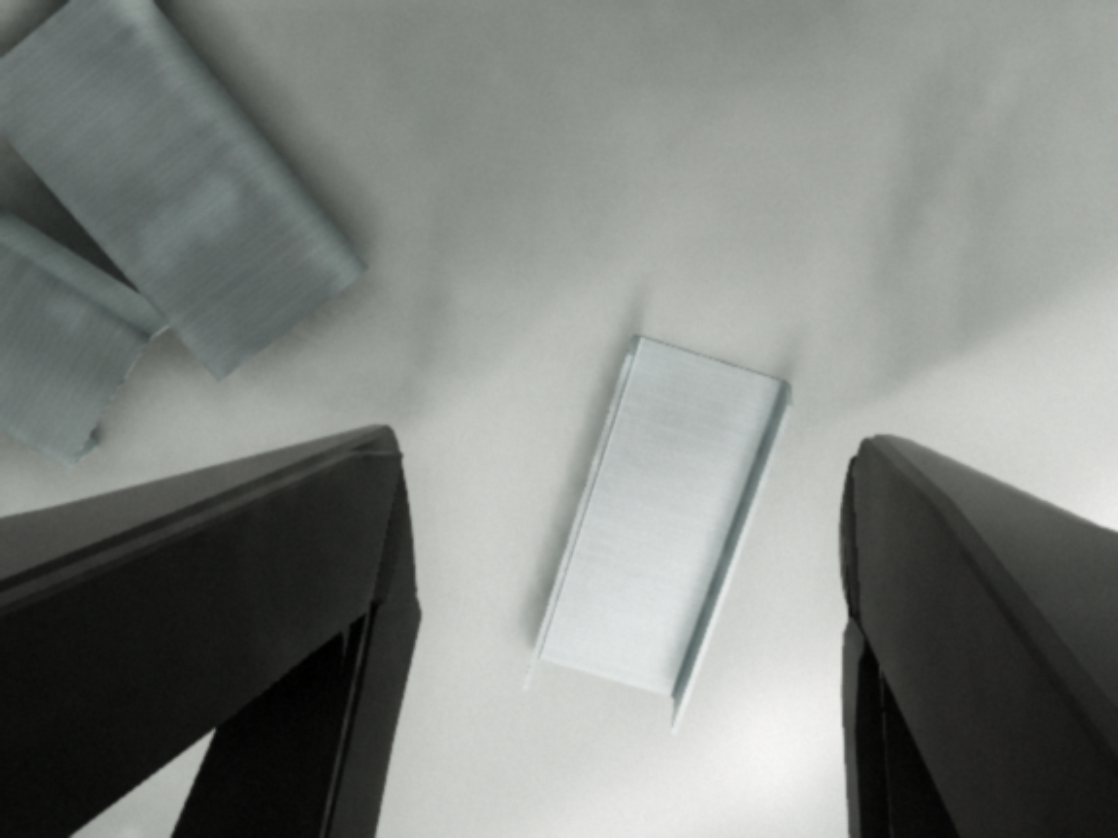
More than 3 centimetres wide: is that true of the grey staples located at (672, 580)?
no
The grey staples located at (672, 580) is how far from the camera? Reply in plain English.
The estimated depth of the grey staples located at (672, 580) from the camera is 11.7 centimetres.
